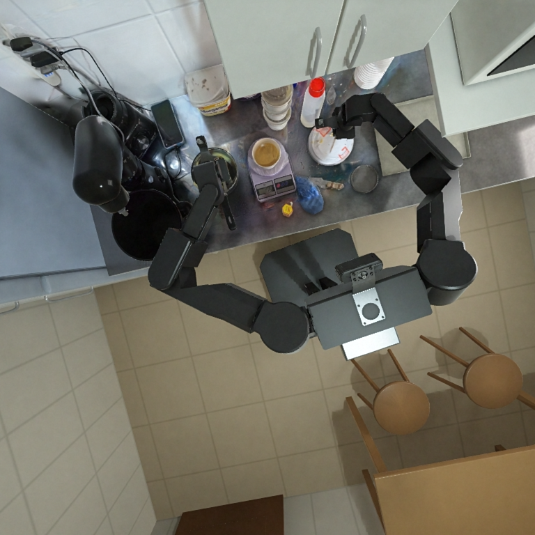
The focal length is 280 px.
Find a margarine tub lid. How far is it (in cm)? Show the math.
Pixel: (200, 83)
Opposite edges: (202, 69), (212, 103)
Span in pixels = sqrt((212 - 202)^2 + (103 - 69)^2) = 35 px
True span: about 12.1 cm
Depth = focal length * true span / span in pixels = 280 * 12.1 / 35 = 96.8 cm
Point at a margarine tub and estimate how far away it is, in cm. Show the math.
Pixel: (218, 109)
Opposite edges: (202, 113), (230, 102)
Span in pixels = sqrt((230 - 202)^2 + (113 - 102)^2) = 30 px
True span: about 11.4 cm
Depth = focal length * true span / span in pixels = 280 * 11.4 / 30 = 106.4 cm
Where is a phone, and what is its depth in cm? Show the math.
Pixel: (168, 136)
Opposite edges: (159, 102), (177, 151)
Span in pixels = sqrt((177 - 159)^2 + (151 - 102)^2) = 52 px
True span: about 19.3 cm
Depth = focal length * true span / span in pixels = 280 * 19.3 / 52 = 103.9 cm
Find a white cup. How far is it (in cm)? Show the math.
Pixel: (262, 154)
Opposite edges: (266, 137), (266, 169)
Span in pixels = 169 - 137 = 32 px
True span: about 11.0 cm
Depth = focal length * true span / span in pixels = 280 * 11.0 / 32 = 96.2 cm
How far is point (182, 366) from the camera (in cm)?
207.1
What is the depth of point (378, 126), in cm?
84.7
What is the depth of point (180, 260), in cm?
73.1
